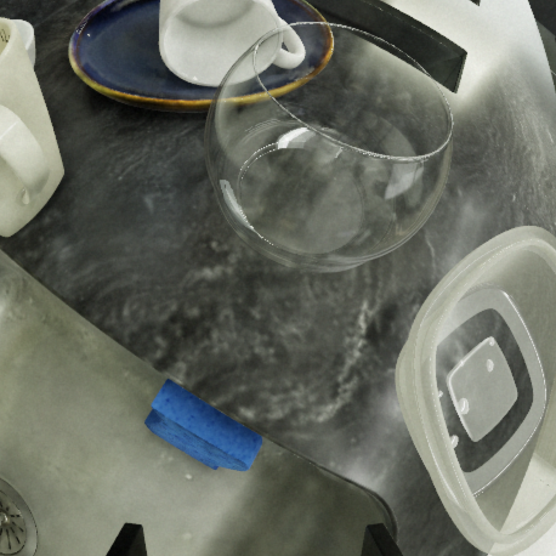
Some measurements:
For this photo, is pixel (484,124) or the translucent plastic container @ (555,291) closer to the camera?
The translucent plastic container @ (555,291)
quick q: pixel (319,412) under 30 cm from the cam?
Yes
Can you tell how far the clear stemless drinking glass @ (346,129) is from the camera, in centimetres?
~21.8 cm
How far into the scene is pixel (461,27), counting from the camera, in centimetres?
~38.8 cm
